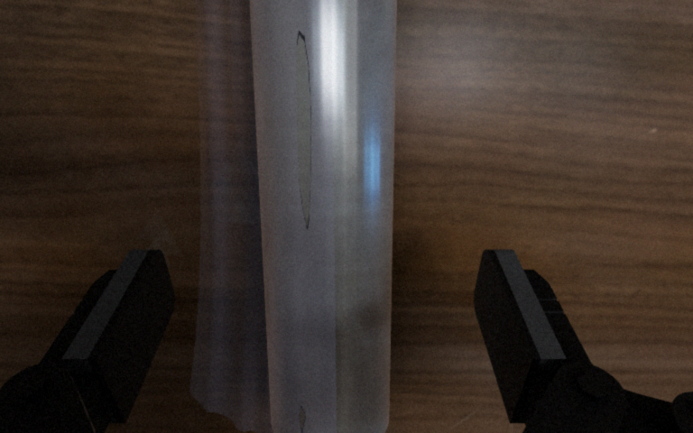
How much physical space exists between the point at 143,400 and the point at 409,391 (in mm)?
114

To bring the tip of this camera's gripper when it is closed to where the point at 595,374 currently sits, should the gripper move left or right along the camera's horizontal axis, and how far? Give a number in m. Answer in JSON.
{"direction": "right", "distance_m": 0.052}

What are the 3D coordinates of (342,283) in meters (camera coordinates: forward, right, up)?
(0.138, -0.001, -0.020)

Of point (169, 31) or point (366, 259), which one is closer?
point (366, 259)

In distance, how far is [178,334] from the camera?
7.48 inches

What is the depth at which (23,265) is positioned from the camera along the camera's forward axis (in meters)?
0.183

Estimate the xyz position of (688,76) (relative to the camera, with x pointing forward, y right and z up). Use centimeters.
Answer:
(16.6, 12.4, 5.1)

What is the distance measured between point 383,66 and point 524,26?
0.065 meters

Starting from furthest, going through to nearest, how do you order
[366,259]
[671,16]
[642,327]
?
[642,327]
[671,16]
[366,259]

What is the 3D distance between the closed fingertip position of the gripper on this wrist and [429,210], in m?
0.062

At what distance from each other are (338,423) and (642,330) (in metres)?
0.133

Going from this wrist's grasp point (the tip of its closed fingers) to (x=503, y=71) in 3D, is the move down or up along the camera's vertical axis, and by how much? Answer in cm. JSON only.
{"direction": "up", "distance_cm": 6.5}

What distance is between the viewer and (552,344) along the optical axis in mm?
92

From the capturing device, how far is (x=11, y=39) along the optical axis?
0.534ft

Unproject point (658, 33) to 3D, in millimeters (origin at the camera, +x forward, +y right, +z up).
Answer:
(163, 111, 65)

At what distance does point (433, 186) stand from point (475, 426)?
0.357 ft

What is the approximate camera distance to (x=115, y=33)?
0.163 m

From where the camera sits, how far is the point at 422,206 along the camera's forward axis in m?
0.177

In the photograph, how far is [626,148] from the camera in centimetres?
17.2

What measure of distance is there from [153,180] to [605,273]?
18.1cm

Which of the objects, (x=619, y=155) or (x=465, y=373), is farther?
(x=465, y=373)

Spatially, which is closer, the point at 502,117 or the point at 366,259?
the point at 366,259

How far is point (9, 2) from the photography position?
160 millimetres

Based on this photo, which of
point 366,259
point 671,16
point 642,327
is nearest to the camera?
point 366,259

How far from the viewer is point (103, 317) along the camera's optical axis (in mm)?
98

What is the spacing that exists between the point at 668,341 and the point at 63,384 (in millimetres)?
216

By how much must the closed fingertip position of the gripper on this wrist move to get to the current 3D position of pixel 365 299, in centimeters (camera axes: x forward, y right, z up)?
(1.2, 1.2, -1.3)
